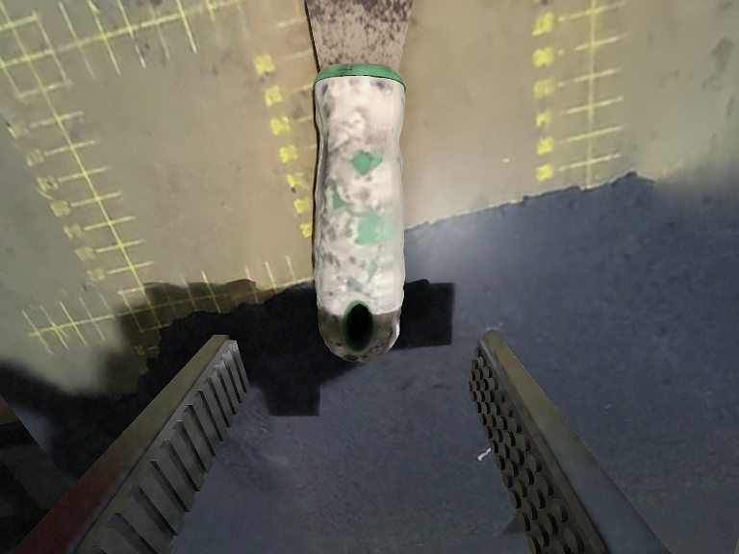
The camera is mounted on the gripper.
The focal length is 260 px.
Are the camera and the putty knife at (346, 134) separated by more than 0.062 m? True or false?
true
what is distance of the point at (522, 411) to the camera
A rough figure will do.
0.06 m
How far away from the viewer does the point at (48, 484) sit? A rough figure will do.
1.14 m
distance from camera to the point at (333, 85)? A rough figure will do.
0.09 m
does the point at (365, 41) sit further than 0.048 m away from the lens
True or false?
true
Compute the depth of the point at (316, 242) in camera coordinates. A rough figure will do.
0.10 m
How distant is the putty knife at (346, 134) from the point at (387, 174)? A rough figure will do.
0.02 m
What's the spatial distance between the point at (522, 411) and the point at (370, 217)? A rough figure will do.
0.07 m
